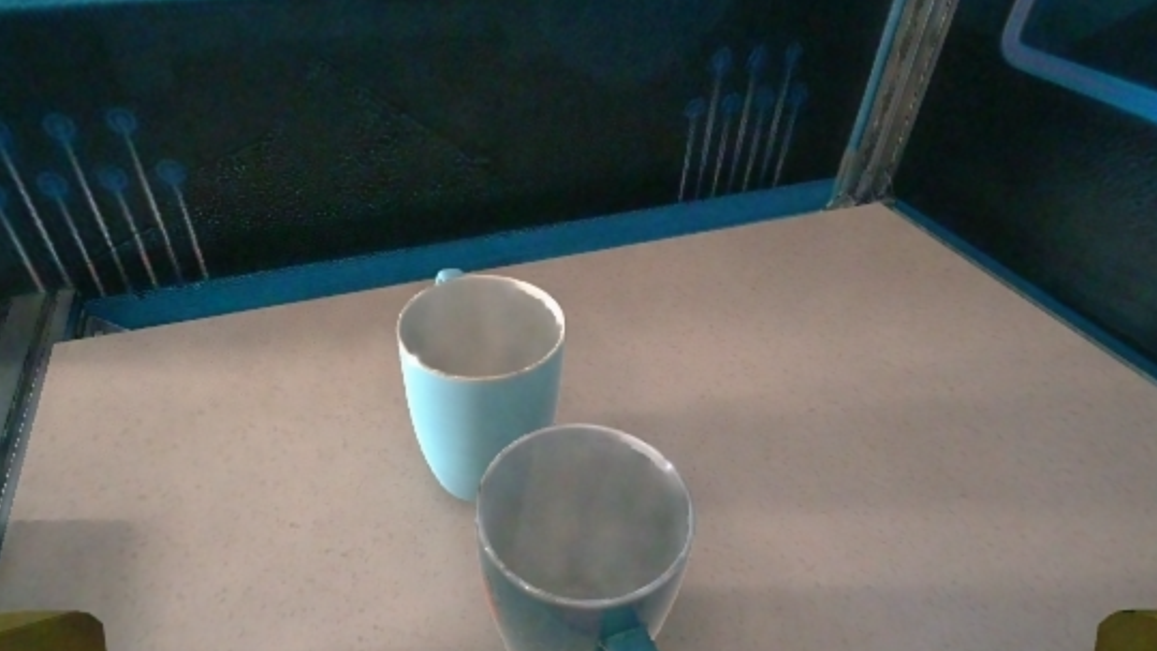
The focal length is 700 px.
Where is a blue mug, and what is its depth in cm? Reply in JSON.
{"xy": [554, 602], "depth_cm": 22.7}
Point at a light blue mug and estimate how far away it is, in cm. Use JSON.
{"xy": [475, 342], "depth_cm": 39.3}
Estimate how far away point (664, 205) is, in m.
0.675
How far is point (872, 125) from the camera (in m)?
0.687
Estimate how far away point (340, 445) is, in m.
0.412
